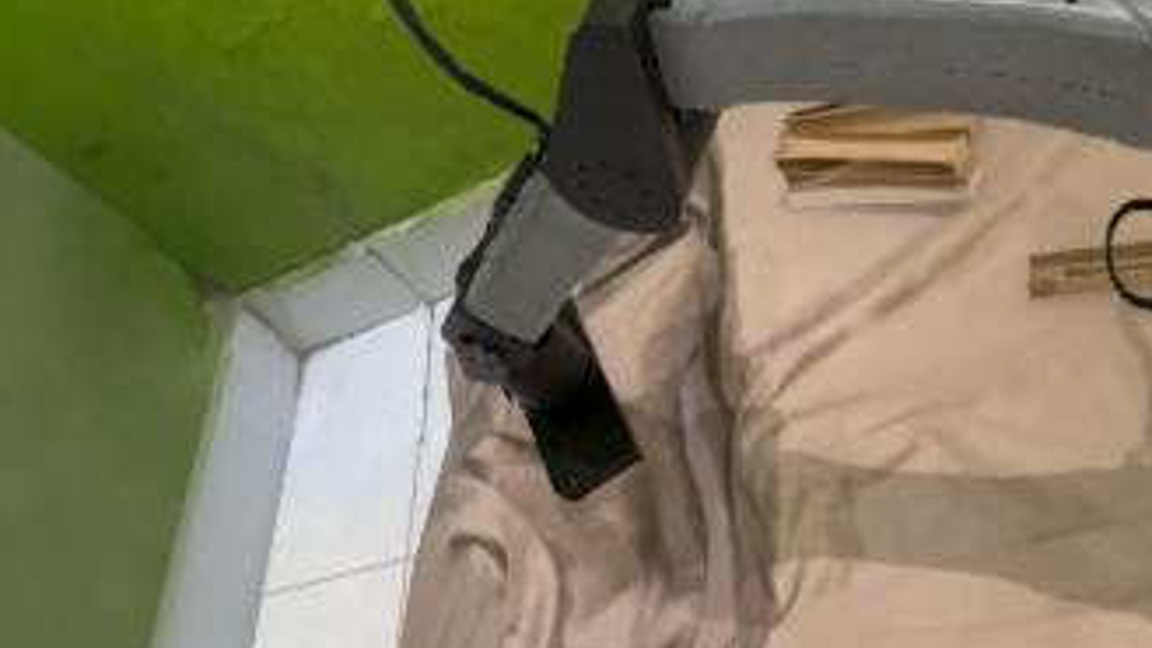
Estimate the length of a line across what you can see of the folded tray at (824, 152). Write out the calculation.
Real size ≈ 13.7 cm
Edges: (771, 154), (966, 154)
Size in the image = 966 - 771 = 195 px
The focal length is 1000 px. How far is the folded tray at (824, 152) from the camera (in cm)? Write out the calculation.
Distance = focal length × real size / size in the image = 1000 × 13.7 / 195 = 70.3 cm
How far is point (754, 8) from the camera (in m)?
0.338
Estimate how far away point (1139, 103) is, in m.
0.309
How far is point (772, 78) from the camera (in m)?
0.362
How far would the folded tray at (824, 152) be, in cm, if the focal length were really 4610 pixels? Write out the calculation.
Distance = focal length × real size / size in the image = 4610 × 13.7 / 195 = 323.9 cm
